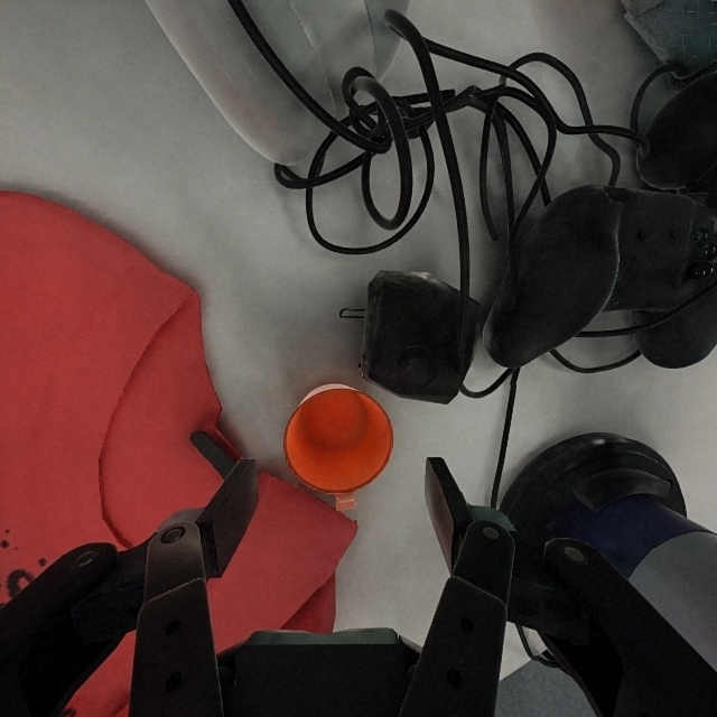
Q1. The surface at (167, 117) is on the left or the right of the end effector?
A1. Left.

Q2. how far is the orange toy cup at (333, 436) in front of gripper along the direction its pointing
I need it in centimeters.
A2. Approximately 5.4 centimeters.

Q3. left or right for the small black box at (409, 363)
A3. Right.

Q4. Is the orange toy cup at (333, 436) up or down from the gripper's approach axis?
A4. Down.

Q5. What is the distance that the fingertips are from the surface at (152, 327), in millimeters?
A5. Approximately 129 millimeters.

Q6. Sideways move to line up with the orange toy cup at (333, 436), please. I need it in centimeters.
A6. Left 1.0 centimeters.

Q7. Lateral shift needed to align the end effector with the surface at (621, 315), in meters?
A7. Right 0.205 meters.

